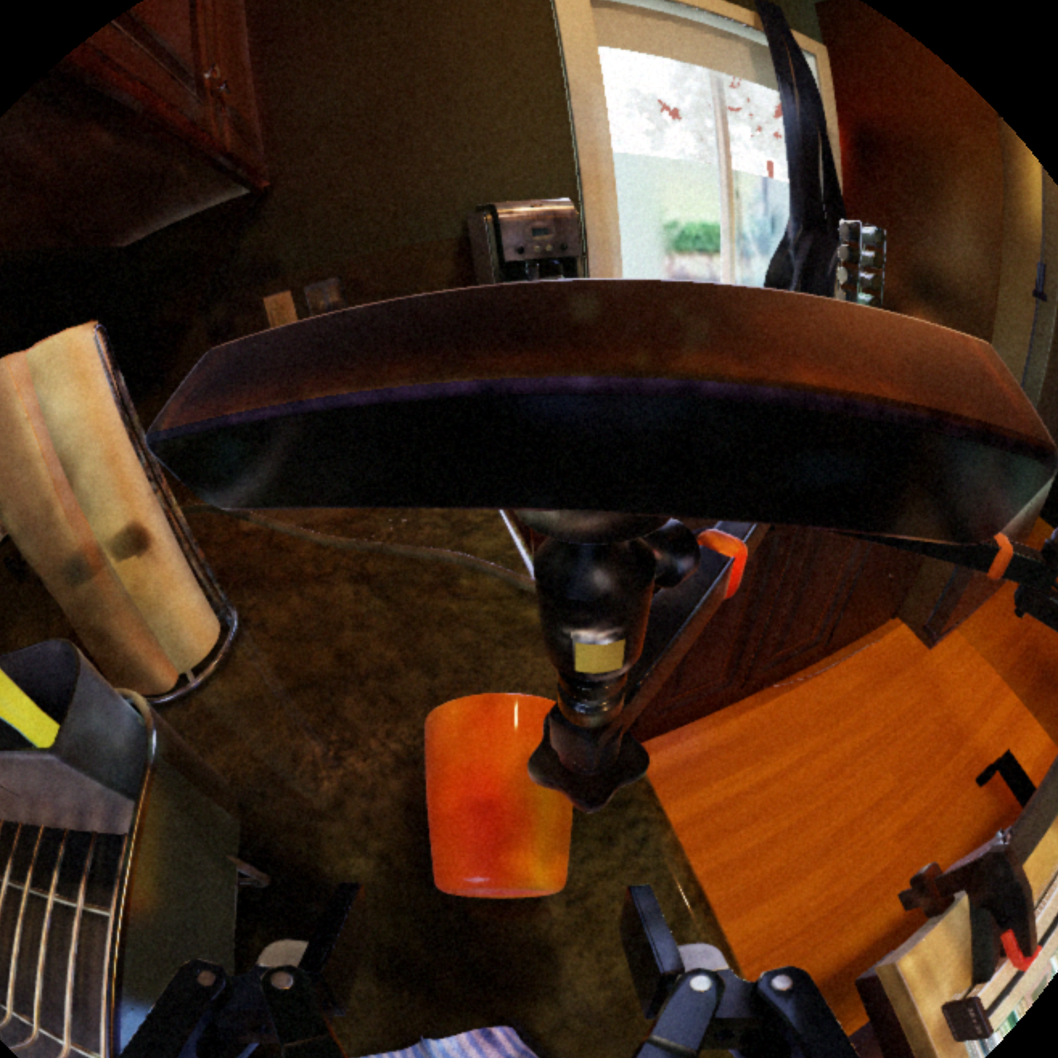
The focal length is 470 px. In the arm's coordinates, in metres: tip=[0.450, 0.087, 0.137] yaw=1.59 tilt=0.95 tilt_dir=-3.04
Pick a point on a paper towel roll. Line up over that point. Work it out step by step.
Paper towel roll: pixel (79, 460)
Spot straight below the gripper: (518, 928)
Offset right in the picture ≈ -0.266 m
Offset up in the picture ≈ 0.184 m
Picture right, in the arm's axes = (cos(yaw), sin(yaw)) = (cos(1.59), sin(1.59)) = (-0.019, 1.000)
Picture up, in the arm's axes = (-sin(yaw), cos(yaw)) = (-1.000, -0.019)
Move = offset right * picture right + offset up * picture up = -0.266 * (-0.019, 1.000) + 0.184 * (-1.000, -0.019) = (-0.179, -0.269) m
Goal = tip + move = (0.450, 0.087) + (-0.179, -0.269) = (0.271, -0.182) m
Distance to move = sqrt((-0.179)^2 + (-0.269)^2) = 0.323 m
Lined up already (within 0.02 m)? 0.323 >= 0.02, so no
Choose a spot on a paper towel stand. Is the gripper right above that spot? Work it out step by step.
Paper towel stand: pixel (118, 373)
Spot straight below the gripper: (518, 928)
Offset right in the picture ≈ -0.255 m
Offset up in the picture ≈ 0.242 m
Picture right, in the arm's axes = (cos(yaw), sin(yaw)) = (cos(1.59), sin(1.59)) = (-0.019, 1.000)
Picture up, in the arm's axes = (-sin(yaw), cos(yaw)) = (-1.000, -0.019)
Move = offset right * picture right + offset up * picture up = -0.255 * (-0.019, 1.000) + 0.242 * (-1.000, -0.019) = (-0.237, -0.260) m
Goal = tip + move = (0.450, 0.087) + (-0.237, -0.260) = (0.213, -0.173) m
Distance to move = sqrt((-0.237)^2 + (-0.260)^2) = 0.352 m
Lined up (within 0.02 m)? 0.352 >= 0.02, so no
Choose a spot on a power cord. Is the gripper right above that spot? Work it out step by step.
Power cord: pixel (290, 531)
Spot straight below the gripper: (518, 928)
Offset right in the picture ≈ -0.188 m
Offset up in the picture ≈ 0.289 m
Picture right, in the arm's axes = (cos(yaw), sin(yaw)) = (cos(1.59), sin(1.59)) = (-0.019, 1.000)
Picture up, in the arm's axes = (-sin(yaw), cos(yaw)) = (-1.000, -0.019)
Move = offset right * picture right + offset up * picture up = -0.188 * (-0.019, 1.000) + 0.289 * (-1.000, -0.019) = (-0.285, -0.193) m
Goal = tip + move = (0.450, 0.087) + (-0.285, -0.193) = (0.165, -0.106) m
Distance to move = sqrt((-0.285)^2 + (-0.193)^2) = 0.344 m
Lined up (within 0.02 m)? 0.344 >= 0.02, so no
